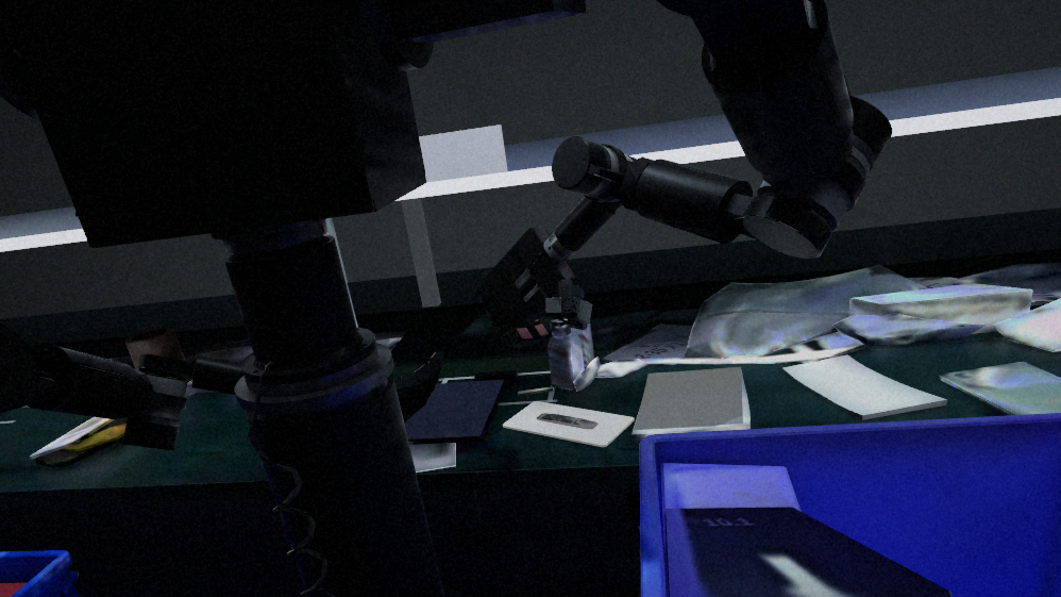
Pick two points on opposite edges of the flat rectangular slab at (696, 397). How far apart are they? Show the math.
Real size ≈ 15.6 cm
Edge pixels: (642, 400), (741, 395)
Size in the image = √((741 − 642)² + (400 − 395)²) = 99 px
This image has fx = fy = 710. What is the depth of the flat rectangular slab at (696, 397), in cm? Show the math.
Depth = focal length × real size / size in the image = 710 × 15.6 / 99 = 111.9 cm
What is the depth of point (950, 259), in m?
1.66
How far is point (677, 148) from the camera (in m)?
1.18
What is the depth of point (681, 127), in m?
1.51
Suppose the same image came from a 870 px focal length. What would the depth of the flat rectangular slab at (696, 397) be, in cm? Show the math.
Depth = focal length × real size / size in the image = 870 × 15.6 / 99 = 137.1 cm
